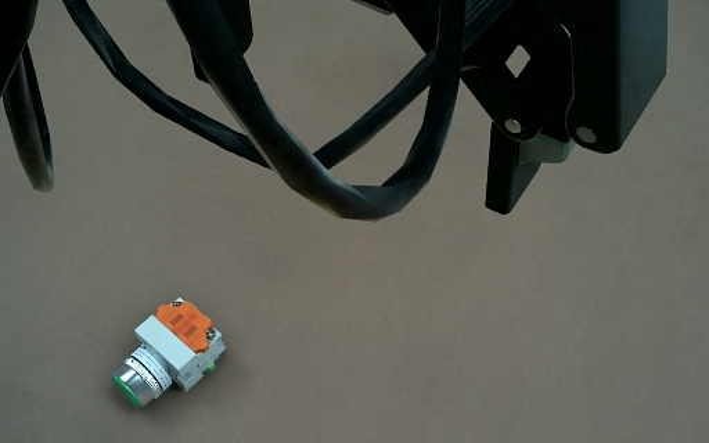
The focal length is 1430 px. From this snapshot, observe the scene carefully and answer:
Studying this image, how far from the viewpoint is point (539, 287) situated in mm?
865

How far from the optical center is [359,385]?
83.3 cm

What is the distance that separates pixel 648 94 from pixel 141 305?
1.896 ft

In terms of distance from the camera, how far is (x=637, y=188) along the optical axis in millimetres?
902

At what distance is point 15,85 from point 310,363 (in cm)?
59.2

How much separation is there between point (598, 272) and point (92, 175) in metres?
0.328

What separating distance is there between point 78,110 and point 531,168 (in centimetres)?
62.3

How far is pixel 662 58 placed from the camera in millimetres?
330

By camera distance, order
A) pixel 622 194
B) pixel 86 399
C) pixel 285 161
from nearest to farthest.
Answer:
pixel 285 161 → pixel 86 399 → pixel 622 194

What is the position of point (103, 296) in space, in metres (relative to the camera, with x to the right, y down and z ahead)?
(-0.153, 0.046, 0.871)

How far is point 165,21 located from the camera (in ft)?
3.250

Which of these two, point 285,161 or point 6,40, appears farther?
point 6,40

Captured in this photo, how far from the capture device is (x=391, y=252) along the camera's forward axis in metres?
0.882

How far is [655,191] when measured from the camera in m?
0.900

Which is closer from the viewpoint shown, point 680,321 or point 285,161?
point 285,161

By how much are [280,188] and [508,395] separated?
7.92 inches

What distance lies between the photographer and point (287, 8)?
0.993m

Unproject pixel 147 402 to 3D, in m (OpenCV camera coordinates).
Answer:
(-0.119, 0.104, 0.818)

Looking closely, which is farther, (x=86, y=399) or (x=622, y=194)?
(x=622, y=194)

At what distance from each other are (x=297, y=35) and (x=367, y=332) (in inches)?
9.36

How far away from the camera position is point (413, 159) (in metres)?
0.240

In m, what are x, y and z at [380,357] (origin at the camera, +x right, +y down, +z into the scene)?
(0.015, 0.080, 0.842)

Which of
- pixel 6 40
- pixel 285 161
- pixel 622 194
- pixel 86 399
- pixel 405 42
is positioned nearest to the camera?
pixel 285 161
